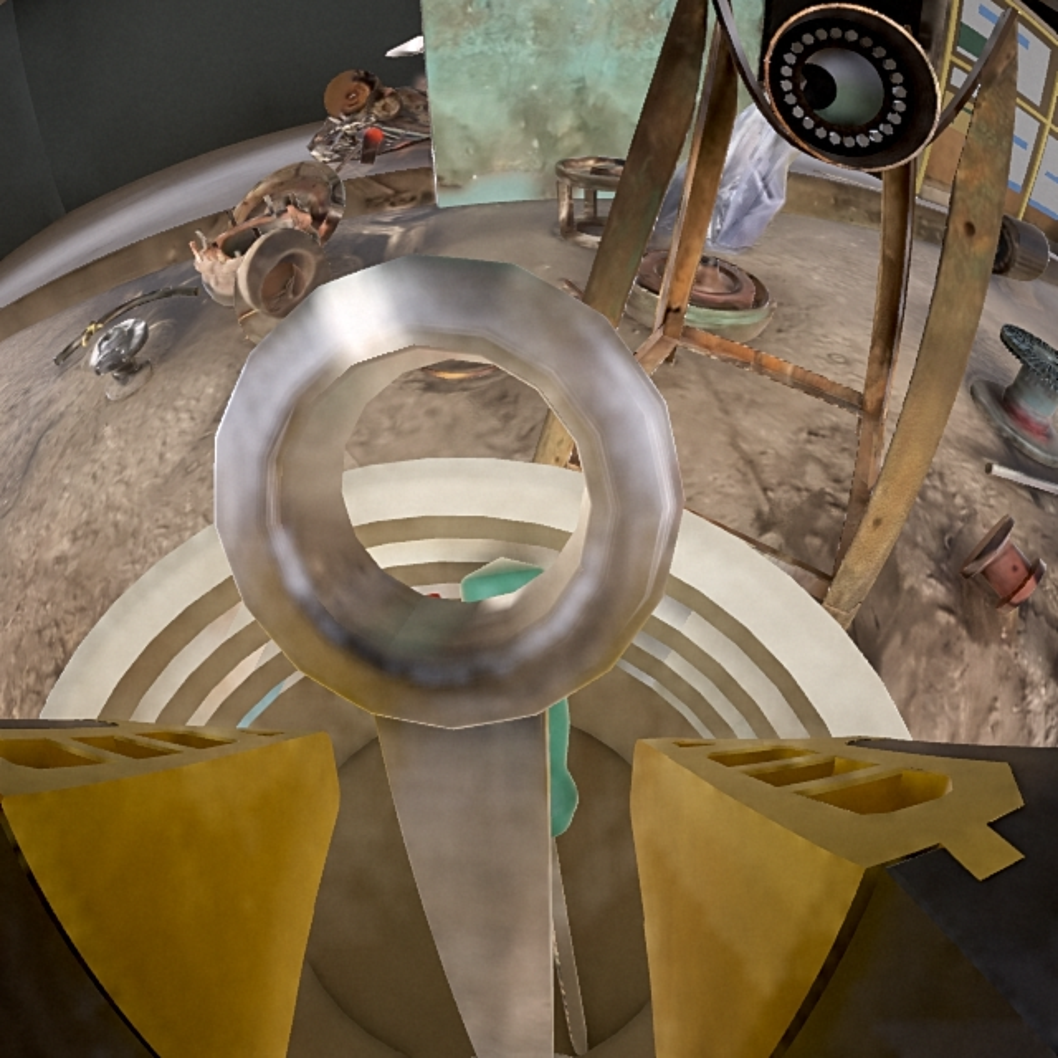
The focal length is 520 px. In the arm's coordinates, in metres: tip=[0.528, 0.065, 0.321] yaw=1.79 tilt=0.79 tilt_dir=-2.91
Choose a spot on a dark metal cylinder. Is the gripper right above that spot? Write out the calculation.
Dark metal cylinder: at (883, 126)
Where the gripper would land: (520, 849)
Gap right in the picture ≈ 0.213 m
Gap up in the picture ≈ 0.277 m
Picture right, in the arm's axes = (cos(yaw), sin(yaw)) = (cos(1.79), sin(1.79)) = (-0.217, 0.976)
Picture up, in the arm's axes = (-sin(yaw), cos(yaw)) = (-0.976, -0.217)
Move = gap right × picture right + gap up × picture up = 0.213 × (-0.217, 0.976) + 0.277 × (-0.976, -0.217) = (-0.317, 0.148) m
New position = tip + move = (0.528, 0.065) + (-0.317, 0.148) = (0.211, 0.213) m
Distance to move = √((-0.317)² + 0.148²) = 0.350 m
Lined up (within 0.02 m)? 0.350 ≥ 0.02, so no
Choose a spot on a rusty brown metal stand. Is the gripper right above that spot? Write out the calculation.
Rusty brown metal stand: at (948, 328)
Where the gripper would land: (520, 849)
Gap right in the picture ≈ 0.263 m
Gap up in the picture ≈ 0.219 m
Picture right, in the arm's axes = (cos(yaw), sin(yaw)) = (cos(1.79), sin(1.79)) = (-0.217, 0.976)
Picture up, in the arm's axes = (-sin(yaw), cos(yaw)) = (-0.976, -0.217)
Move = gap right × picture right + gap up × picture up = 0.263 × (-0.217, 0.976) + 0.219 × (-0.976, -0.217) = (-0.271, 0.209) m
New position = tip + move = (0.528, 0.065) + (-0.271, 0.209) = (0.257, 0.274) m
Distance to move = √((-0.271)² + 0.209²) = 0.342 m
Lined up (within 0.02 m)? 0.342 ≥ 0.02, so no
